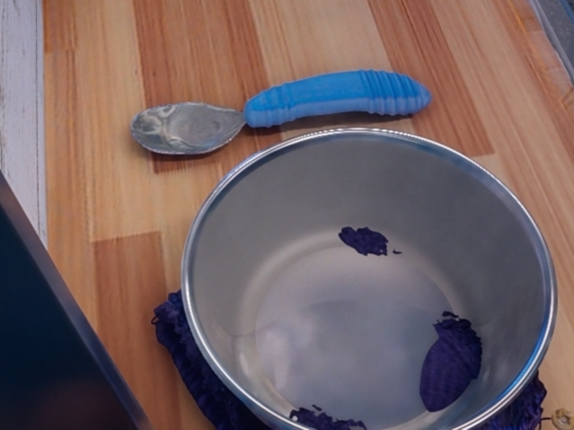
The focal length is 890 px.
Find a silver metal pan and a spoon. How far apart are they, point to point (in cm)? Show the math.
Silver metal pan: at (297, 337), depth ≈ 32.0 cm
Spoon: at (379, 96), depth ≈ 38.7 cm
Difference in the image plane ≈ 10.1 cm
Depth difference = 38.7 - 32.0 = 6.7 cm
Distance = √(difference in the image plane² + depth difference²) = √(10.1² + 6.7²) = 12.1 cm
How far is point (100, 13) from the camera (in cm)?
46.0
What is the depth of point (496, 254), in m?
0.31
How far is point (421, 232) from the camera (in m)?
0.34
